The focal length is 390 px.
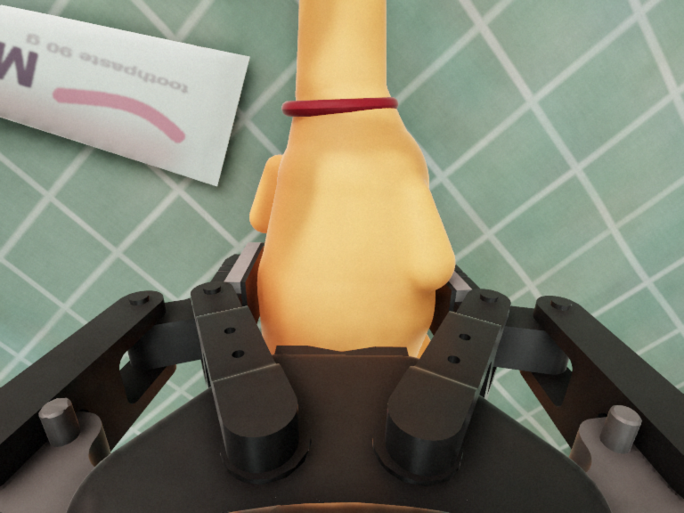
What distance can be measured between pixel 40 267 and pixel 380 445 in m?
0.209

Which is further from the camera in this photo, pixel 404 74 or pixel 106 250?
pixel 106 250

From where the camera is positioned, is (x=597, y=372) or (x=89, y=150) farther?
(x=89, y=150)

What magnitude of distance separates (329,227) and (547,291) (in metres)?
0.143

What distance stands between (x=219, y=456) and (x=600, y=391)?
78 mm

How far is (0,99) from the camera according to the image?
14.8cm

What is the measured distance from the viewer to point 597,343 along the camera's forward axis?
0.301ft

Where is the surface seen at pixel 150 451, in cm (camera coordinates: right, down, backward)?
(-3.2, 3.2, -6.4)

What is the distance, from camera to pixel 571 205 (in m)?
0.182

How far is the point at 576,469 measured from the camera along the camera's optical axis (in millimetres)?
62

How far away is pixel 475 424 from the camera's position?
0.230 feet

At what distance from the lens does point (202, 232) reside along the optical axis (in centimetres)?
18.8

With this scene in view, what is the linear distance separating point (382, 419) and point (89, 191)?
0.177 meters

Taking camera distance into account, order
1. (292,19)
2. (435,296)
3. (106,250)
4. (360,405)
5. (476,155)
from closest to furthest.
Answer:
(360,405), (435,296), (292,19), (476,155), (106,250)

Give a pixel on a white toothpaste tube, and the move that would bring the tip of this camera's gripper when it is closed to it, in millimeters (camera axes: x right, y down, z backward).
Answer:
[154,81], offset (-73, -73, 4)

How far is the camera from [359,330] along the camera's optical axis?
0.380 ft

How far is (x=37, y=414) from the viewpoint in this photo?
70 mm

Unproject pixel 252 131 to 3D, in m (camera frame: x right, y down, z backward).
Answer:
(-0.039, -0.054, -0.169)
